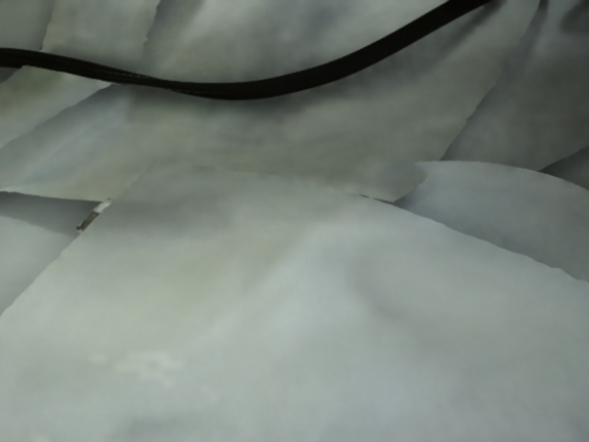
Of the two, the surface at (342, 47) and the surface at (132, 410), the one nearest the camera is the surface at (132, 410).
The surface at (21, 51) is at a depth of 103 cm.
The distance from the camera to the surface at (466, 24) is 101 cm.
Out of the surface at (94, 11) and the surface at (376, 326), the one further from the camera is the surface at (94, 11).
Seen from the camera, the kettle power cord at (417, 28) lies at a depth of 100 cm.
